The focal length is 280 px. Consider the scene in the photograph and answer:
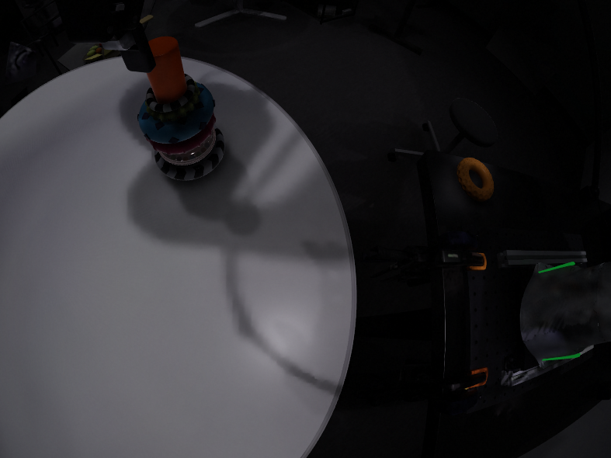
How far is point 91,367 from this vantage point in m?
0.267

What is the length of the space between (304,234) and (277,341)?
0.466 ft

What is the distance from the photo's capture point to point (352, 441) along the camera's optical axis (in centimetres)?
119.0

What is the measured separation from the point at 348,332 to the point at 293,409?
0.119 metres

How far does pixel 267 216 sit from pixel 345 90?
1.880 m

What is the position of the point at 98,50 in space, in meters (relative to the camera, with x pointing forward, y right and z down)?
(1.171, -1.266, -1.108)

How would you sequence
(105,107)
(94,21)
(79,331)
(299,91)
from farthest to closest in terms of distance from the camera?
(299,91)
(105,107)
(79,331)
(94,21)

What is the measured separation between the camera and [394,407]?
1.279 m

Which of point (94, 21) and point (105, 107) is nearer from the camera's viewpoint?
point (94, 21)

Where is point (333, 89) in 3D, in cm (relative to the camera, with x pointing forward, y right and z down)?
(190.7, 22.1, -101.6)

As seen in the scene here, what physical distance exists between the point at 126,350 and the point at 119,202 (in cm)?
20.8

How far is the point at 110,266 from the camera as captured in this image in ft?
1.037

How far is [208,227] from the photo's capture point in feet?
1.171

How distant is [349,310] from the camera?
1.151 feet

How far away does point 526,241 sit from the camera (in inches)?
17.40

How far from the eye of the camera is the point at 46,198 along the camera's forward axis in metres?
0.324

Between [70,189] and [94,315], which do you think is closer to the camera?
[94,315]
